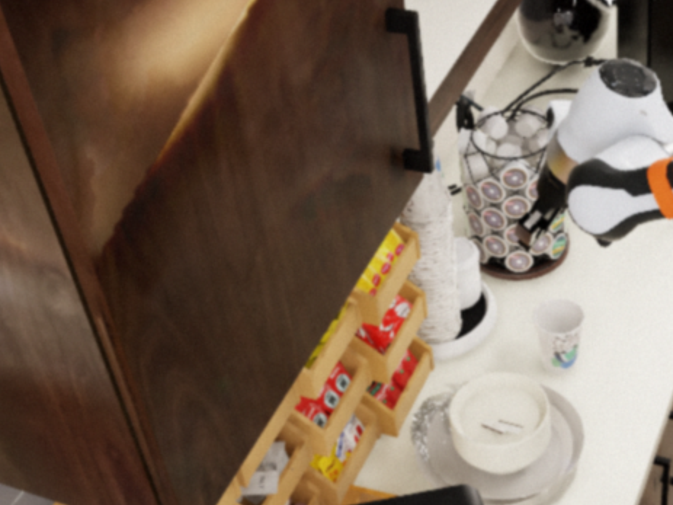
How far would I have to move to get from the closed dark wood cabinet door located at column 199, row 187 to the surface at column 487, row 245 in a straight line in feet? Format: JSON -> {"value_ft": 4.0}
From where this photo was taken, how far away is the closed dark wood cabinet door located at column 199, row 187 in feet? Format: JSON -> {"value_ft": 3.4}
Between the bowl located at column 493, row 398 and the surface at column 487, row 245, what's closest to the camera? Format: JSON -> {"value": "bowl located at column 493, row 398"}
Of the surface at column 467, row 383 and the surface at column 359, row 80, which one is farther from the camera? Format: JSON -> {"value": "surface at column 467, row 383"}
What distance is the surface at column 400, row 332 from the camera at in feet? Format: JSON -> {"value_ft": 6.3}
